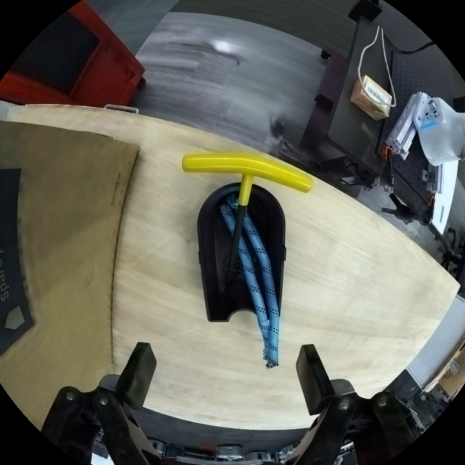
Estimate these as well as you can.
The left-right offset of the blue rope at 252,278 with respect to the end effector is 1 inch to the right.
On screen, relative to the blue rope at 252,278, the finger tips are lower.
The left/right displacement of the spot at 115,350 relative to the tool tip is 11 inches to the left.
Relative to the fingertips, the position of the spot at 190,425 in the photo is lower.
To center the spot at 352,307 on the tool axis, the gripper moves 9 inches to the right and 5 inches down.
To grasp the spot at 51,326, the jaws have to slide left.
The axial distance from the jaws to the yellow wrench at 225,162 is 4 inches.
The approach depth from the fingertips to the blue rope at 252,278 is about 5 inches.
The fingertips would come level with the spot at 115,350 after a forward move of 7 inches.
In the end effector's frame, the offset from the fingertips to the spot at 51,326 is 8 inches to the left, 2 inches down and 1 inch forward.
